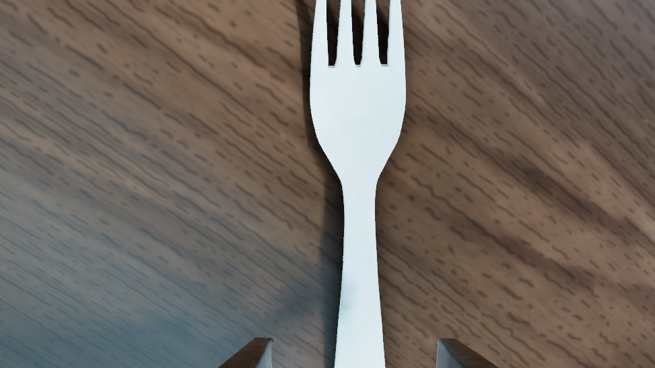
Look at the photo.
Q: What depth would a depth sensor at the camera report for the plastic fork at (344, 100) in inches? No need to be exact. Number only.
A: 8
Q: What is the direct line distance between the point at (89, 251) and the plastic fork at (344, 100) in inches? No need to be exact. Number only.
A: 4
Q: When you look at this photo, can you tell me which of the two, the point at (334, 268) or the point at (645, 13), is positioned farther away from the camera that took it?
A: point at (334, 268)
